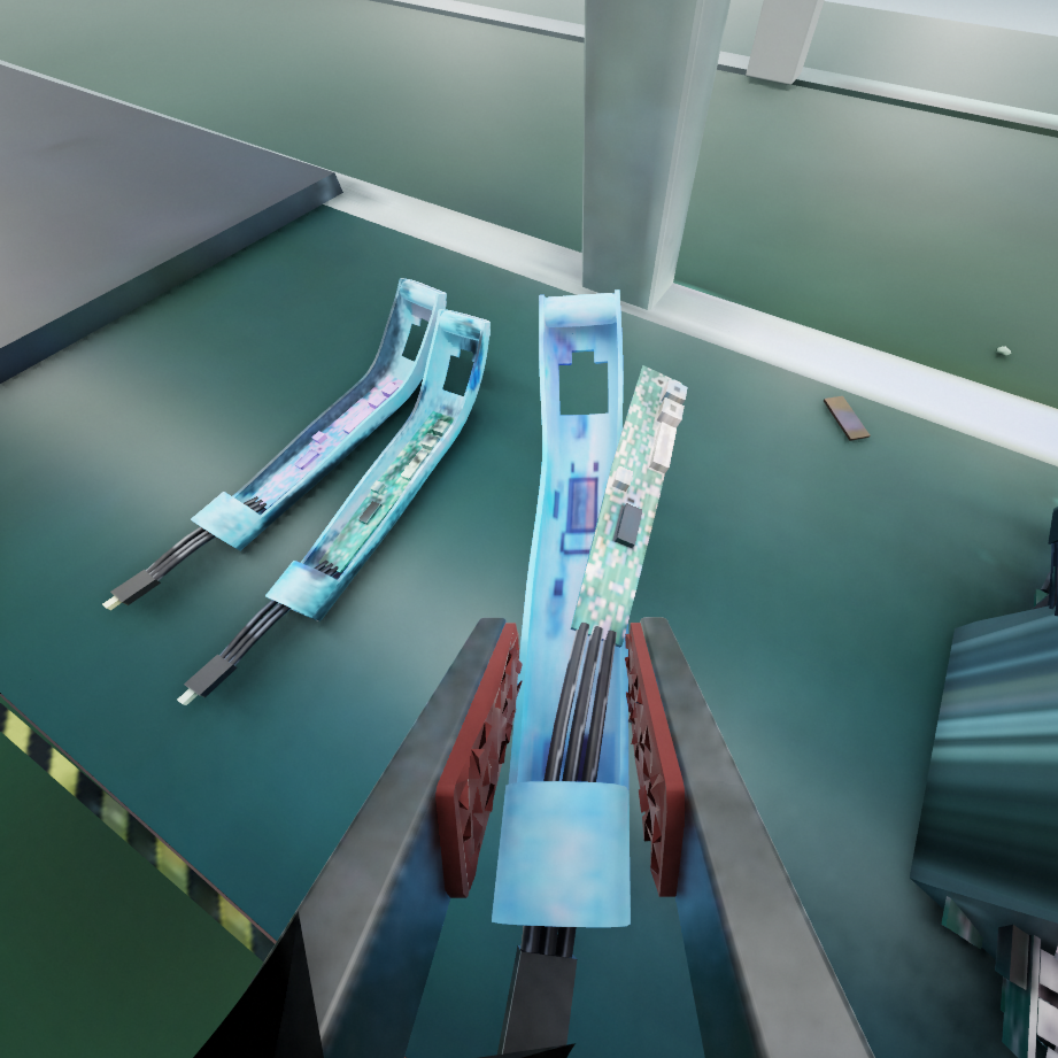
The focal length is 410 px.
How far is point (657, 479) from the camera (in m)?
0.11
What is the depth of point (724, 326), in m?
0.26
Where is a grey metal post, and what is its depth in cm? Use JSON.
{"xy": [638, 47], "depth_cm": 17.6}
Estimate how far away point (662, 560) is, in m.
0.19
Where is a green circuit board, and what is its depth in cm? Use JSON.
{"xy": [633, 453], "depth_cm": 11.3}
